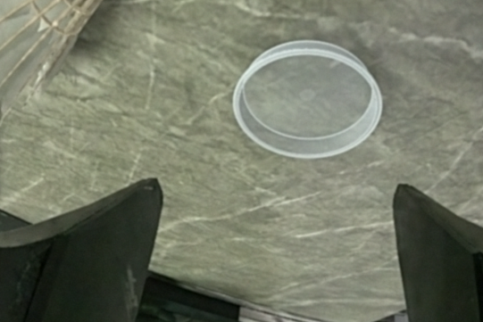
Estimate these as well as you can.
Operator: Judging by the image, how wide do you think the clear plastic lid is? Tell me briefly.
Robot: Close to 2.6 inches.
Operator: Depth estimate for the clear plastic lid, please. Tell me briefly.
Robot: 7.7 inches or so.
